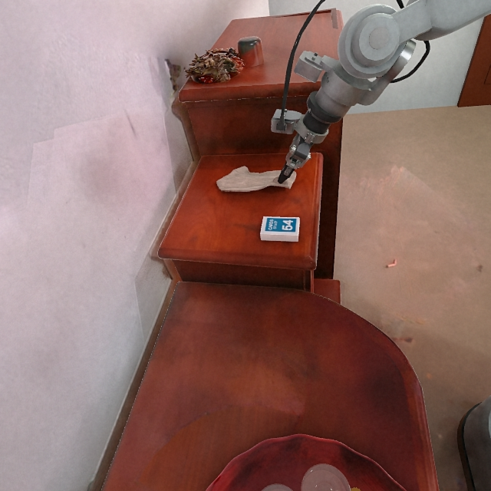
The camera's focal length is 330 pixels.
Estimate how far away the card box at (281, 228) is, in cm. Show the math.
True size ~ 7.9 cm
Edge pixels: (260, 228), (299, 229)
Size in the image = sqrt((299 - 260)**2 + (229 - 228)**2) = 39 px
Depth = focal length * true size / size in the image = 330 * 7.9 / 39 = 66.8 cm
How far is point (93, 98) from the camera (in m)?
0.609
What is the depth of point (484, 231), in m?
1.680
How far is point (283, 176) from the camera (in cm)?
70.3
